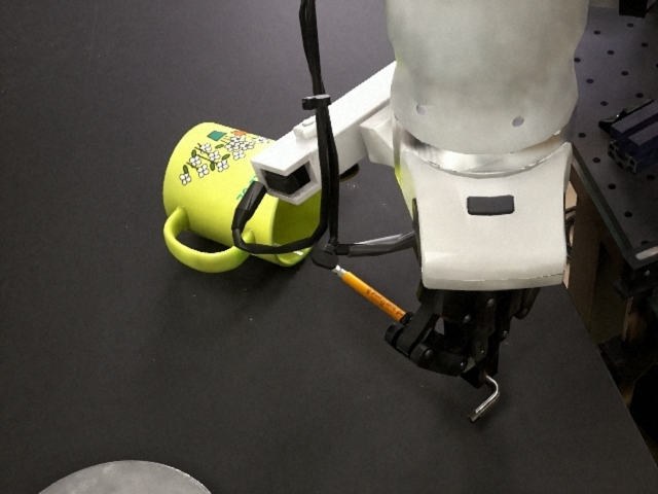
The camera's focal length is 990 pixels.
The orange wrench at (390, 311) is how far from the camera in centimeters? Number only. 67
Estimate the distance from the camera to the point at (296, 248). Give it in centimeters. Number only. 49
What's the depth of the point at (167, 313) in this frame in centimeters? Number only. 72
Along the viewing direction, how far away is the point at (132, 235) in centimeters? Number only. 77
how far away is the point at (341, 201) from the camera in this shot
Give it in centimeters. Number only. 77
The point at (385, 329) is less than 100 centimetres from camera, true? yes
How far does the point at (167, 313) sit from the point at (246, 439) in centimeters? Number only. 13
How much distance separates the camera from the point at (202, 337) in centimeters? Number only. 70
